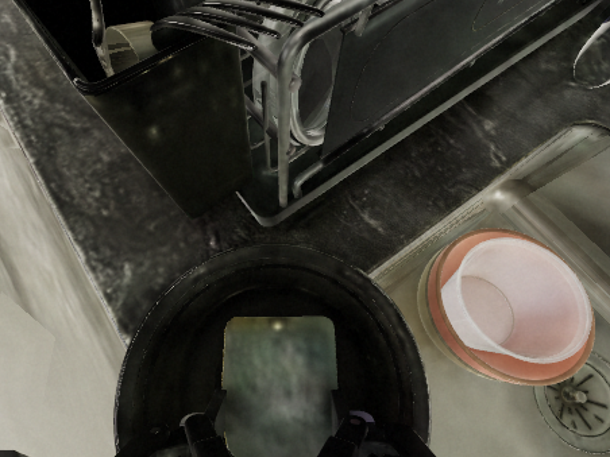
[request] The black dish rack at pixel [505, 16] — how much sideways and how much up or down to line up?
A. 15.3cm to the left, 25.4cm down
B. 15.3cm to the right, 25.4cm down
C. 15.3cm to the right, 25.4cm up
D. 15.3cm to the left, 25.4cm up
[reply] C
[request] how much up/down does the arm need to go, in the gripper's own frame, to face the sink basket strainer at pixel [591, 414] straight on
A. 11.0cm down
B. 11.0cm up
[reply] A
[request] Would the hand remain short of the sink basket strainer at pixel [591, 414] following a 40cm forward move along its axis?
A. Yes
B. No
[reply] B
